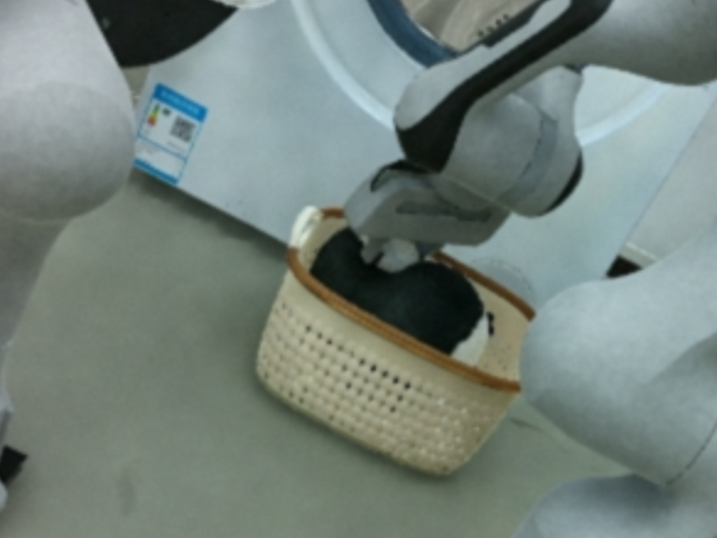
1. Camera distance of pixel column 357, row 335? Report lengths in cm. Roughly is fine.
115 centimetres from the camera.
2. Could you tell me how far apart pixel column 96, row 45 and pixel column 116, row 151 really are? Report lengths in cm. Roughly is fine.
Approximately 7 centimetres.
3. i need the depth for pixel column 516, row 148
Report lengths in cm. Roughly is fine.
That's 104 centimetres.
4. Please tell me the depth of pixel column 227, row 249 as seen from the camera. Report lengths in cm. Roughly is fine.
Pixel column 227, row 249 sits about 147 centimetres away.
5. How far do you reckon pixel column 516, row 148 is from pixel column 23, row 67? Report lengths in cm. Roughly is fine.
Looks like 49 centimetres.
6. How far off is pixel column 96, row 45 from whoever took this picture? Report lengths in cm. Roughly is fine.
The camera is 73 centimetres from pixel column 96, row 45.
